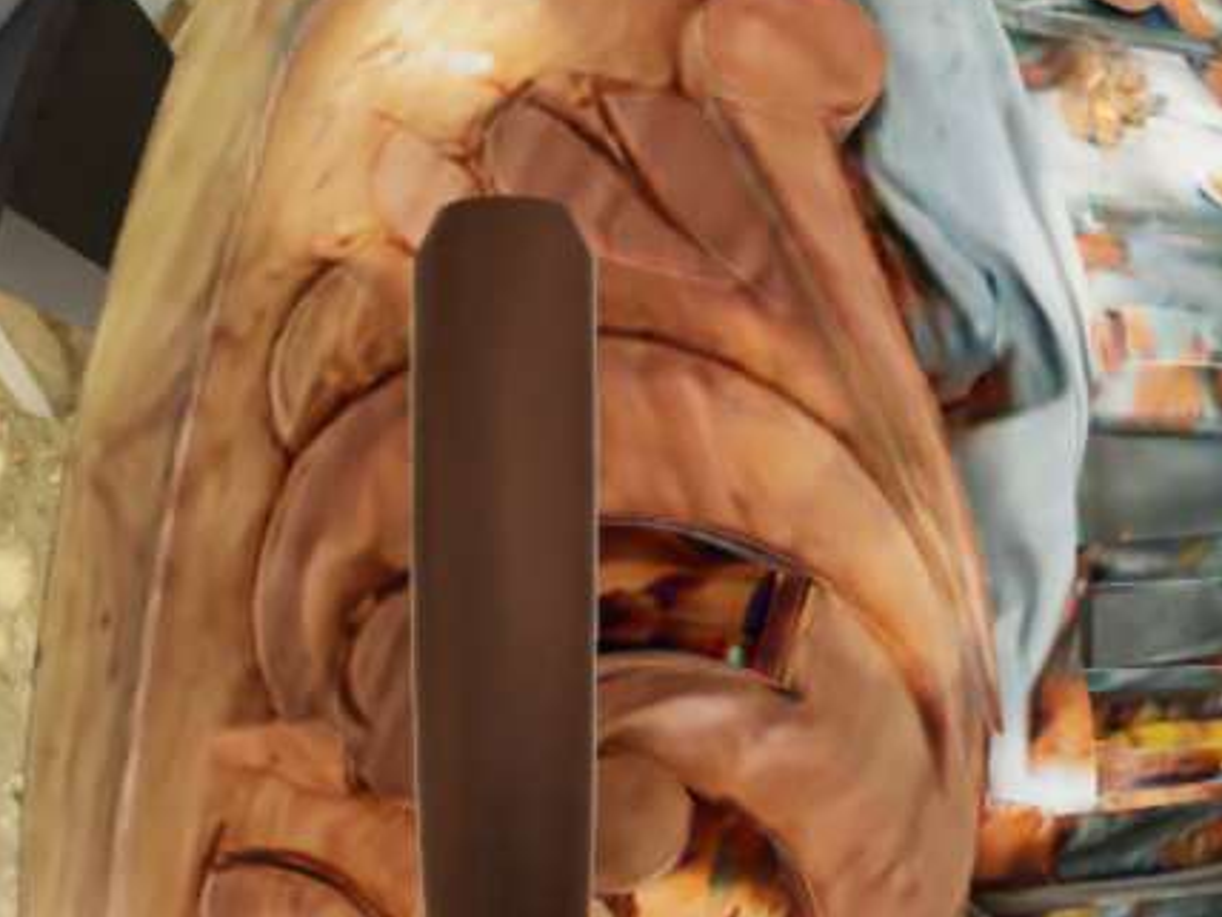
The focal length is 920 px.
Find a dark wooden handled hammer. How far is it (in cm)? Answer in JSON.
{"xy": [478, 784], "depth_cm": 11.7}
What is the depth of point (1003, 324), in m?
0.169
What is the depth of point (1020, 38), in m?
0.195
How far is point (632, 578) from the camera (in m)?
0.195
